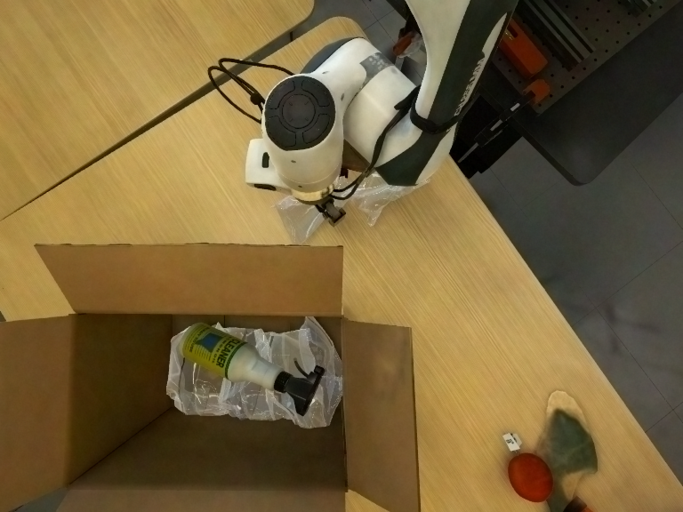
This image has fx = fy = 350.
| the red ball at [526, 475] z-depth | 623 millimetres |
| the spray bottle at [235, 360] camera depth | 568 millimetres |
| closer one (point [542, 492], point [68, 266]) | point [68, 266] |
| camera-to-point [675, 70] distance | 614 millimetres |
| point [402, 300] camera depth | 701 millimetres |
